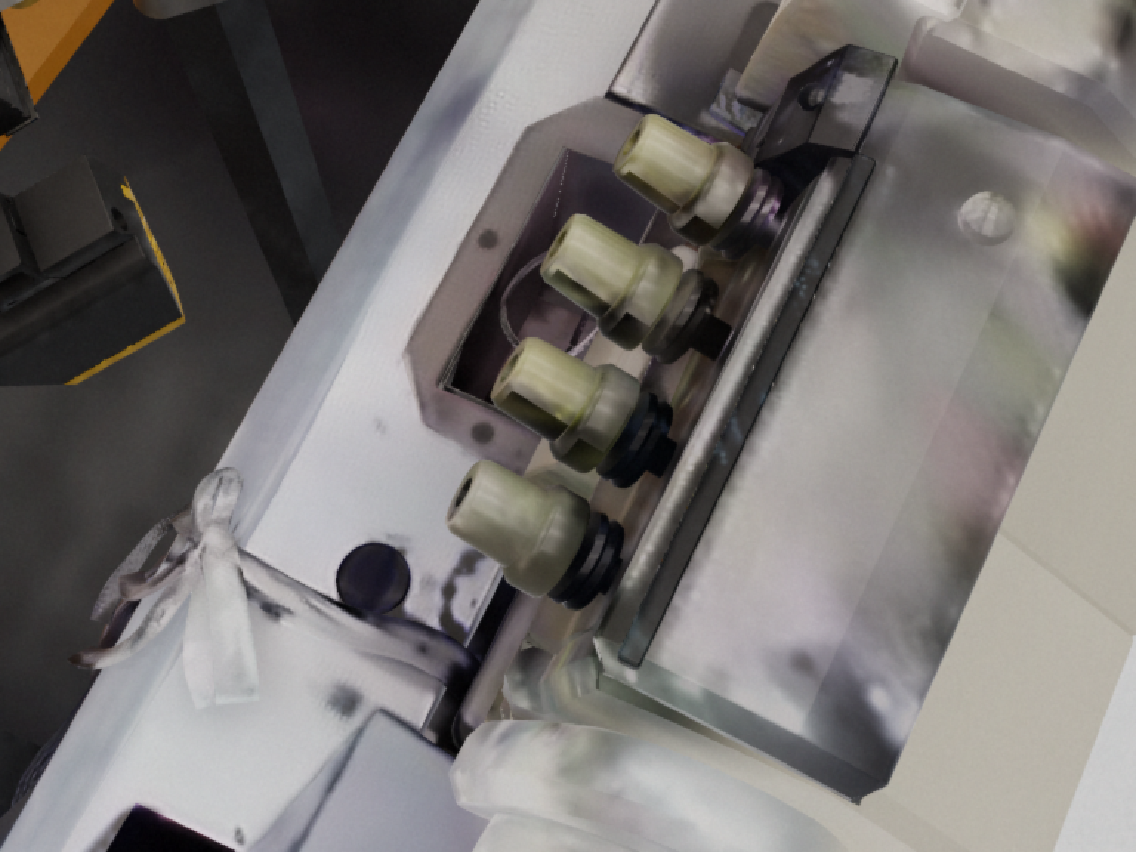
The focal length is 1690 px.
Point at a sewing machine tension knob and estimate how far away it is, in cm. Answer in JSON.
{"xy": [642, 280], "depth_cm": 41.8}
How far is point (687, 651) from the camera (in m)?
0.375
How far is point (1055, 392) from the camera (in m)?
0.401
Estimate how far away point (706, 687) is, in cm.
37.3
